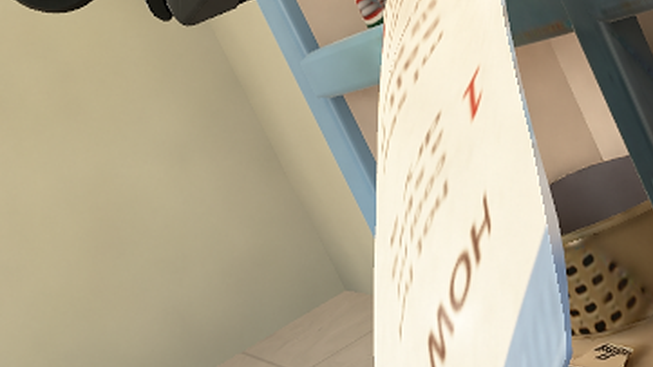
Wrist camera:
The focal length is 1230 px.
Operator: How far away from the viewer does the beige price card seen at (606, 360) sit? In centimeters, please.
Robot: around 110.9 cm
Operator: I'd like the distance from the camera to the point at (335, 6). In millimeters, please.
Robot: around 1312 mm
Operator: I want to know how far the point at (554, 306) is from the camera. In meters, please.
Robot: around 0.064 m
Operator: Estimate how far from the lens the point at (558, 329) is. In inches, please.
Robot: around 2.5 in
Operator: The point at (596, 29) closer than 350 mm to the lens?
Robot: no
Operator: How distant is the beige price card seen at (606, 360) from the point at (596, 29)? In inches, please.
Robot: around 16.6 in
